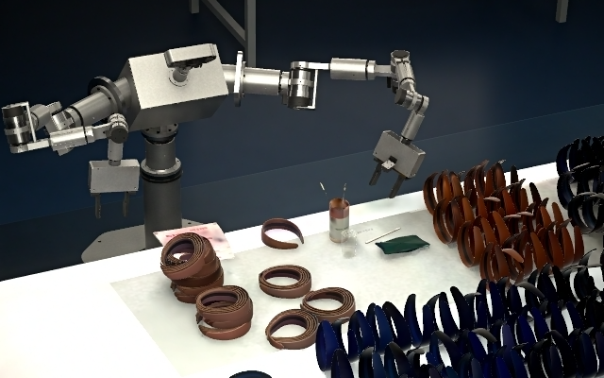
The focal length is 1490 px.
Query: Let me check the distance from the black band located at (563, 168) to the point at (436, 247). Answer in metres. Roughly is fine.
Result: 0.6 m
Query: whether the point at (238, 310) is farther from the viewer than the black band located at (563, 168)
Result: Nope
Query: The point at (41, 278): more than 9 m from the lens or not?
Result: Nope
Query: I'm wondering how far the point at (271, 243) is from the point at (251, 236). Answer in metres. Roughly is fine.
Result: 0.1 m
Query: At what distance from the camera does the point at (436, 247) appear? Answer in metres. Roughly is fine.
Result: 4.6 m
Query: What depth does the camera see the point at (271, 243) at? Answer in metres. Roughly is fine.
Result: 4.6 m
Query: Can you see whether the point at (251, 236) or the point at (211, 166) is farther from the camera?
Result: The point at (211, 166)
